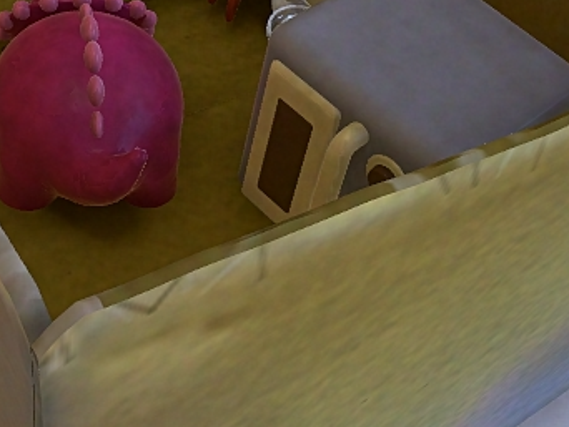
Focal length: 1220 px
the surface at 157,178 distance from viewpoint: 202mm
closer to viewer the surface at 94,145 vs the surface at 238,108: the surface at 94,145
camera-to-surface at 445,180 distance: 119mm
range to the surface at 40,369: 104mm
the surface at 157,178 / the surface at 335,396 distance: 71mm
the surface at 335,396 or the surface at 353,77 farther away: the surface at 353,77
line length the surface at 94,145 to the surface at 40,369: 90mm
